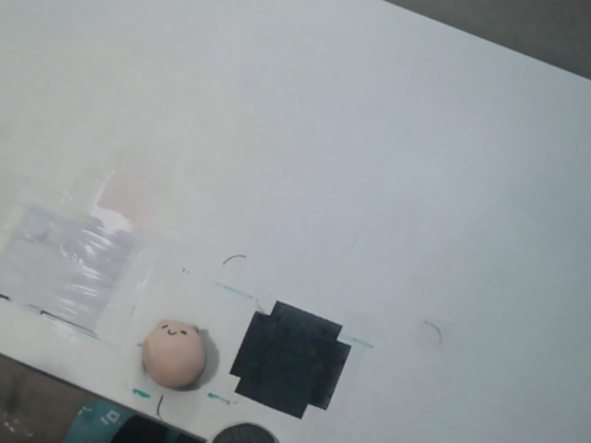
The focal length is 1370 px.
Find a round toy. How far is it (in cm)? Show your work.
Location: (173, 355)
Edges: (174, 319), (174, 388)
Size in the image = 388 - 319 = 69 px
Physical size ~ 9.7 cm
Distance from the camera = focal length * physical size / size in the image = 1370 * 9.7 / 69 = 192.6 cm
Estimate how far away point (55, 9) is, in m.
2.195
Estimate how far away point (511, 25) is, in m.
3.095
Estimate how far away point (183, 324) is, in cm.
195.0
